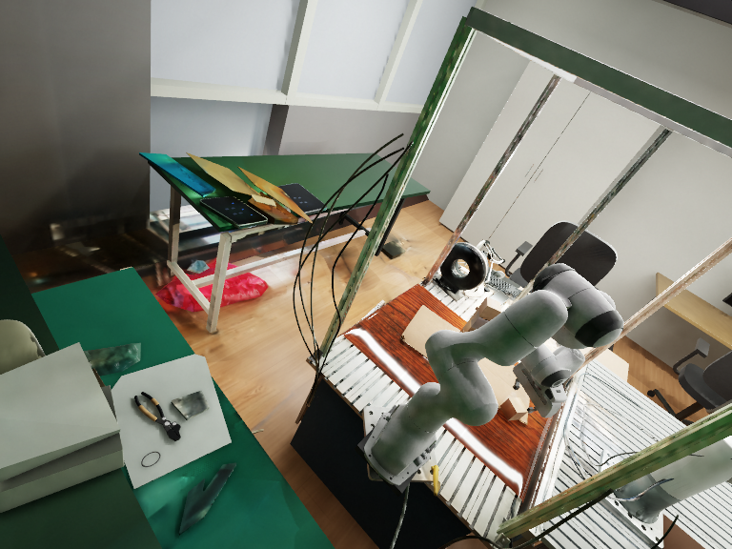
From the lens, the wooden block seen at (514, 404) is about 135.2 cm away.
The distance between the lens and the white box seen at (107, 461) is 54.6 cm.
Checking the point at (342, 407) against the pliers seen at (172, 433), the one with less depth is the pliers seen at (172, 433).
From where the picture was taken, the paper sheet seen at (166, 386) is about 101.8 cm away.
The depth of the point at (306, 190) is 212.9 cm.
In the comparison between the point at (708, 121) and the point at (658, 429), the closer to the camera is the point at (708, 121).
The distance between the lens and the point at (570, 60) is 60.5 cm.
